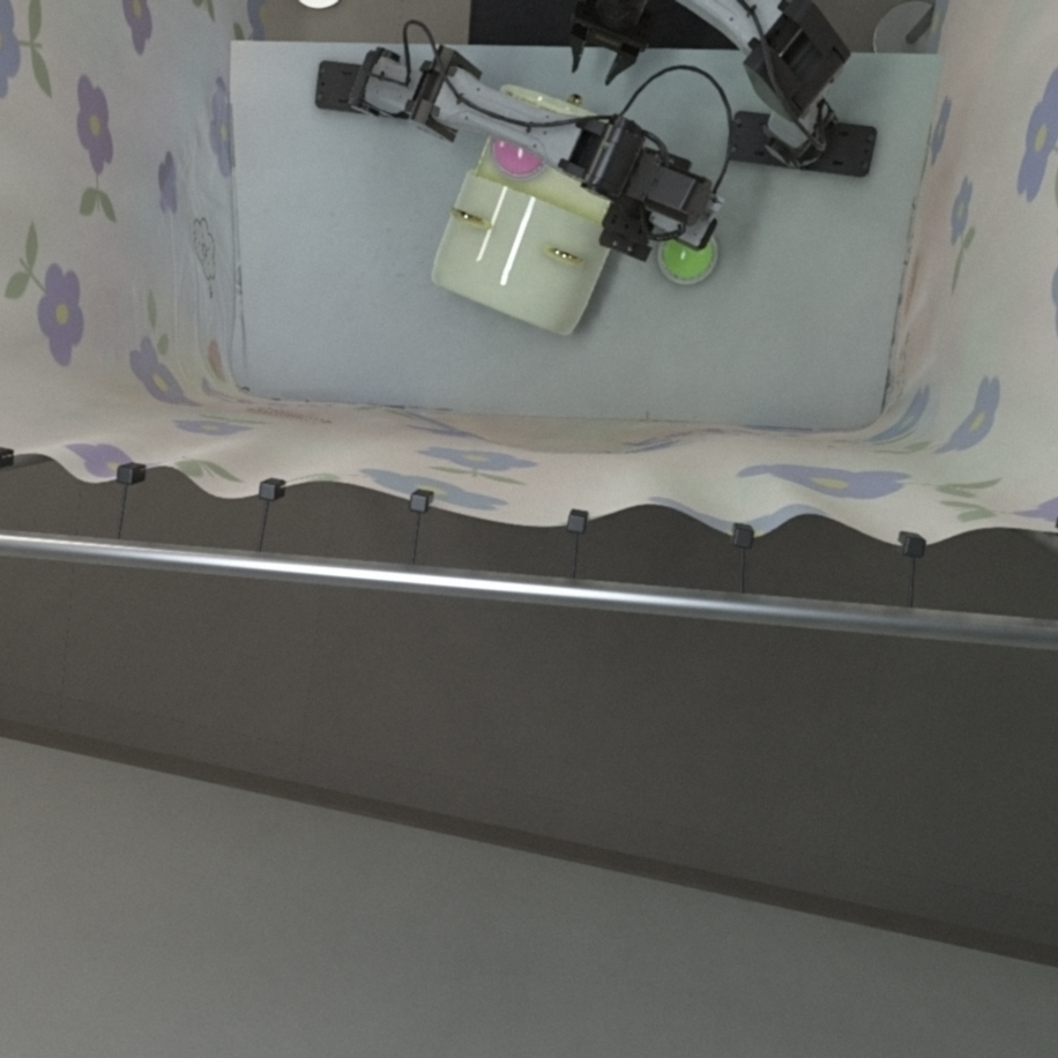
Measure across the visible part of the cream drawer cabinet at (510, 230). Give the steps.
Real size ~ 22.1 cm
Opposite edges: (454, 206), (601, 269)
Apparent size = sqrt((601 - 454)**2 + (269 - 206)**2) = 160 px
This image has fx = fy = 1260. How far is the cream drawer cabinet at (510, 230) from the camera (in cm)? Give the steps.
Distance from the camera = focal length * real size / apparent size = 1260 * 22.1 / 160 = 174.0 cm
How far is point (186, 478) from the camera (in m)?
2.859
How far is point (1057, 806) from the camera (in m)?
2.627
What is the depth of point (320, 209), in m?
1.954
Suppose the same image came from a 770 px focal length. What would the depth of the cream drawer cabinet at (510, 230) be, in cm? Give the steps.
Distance from the camera = focal length * real size / apparent size = 770 * 22.1 / 160 = 106.4 cm
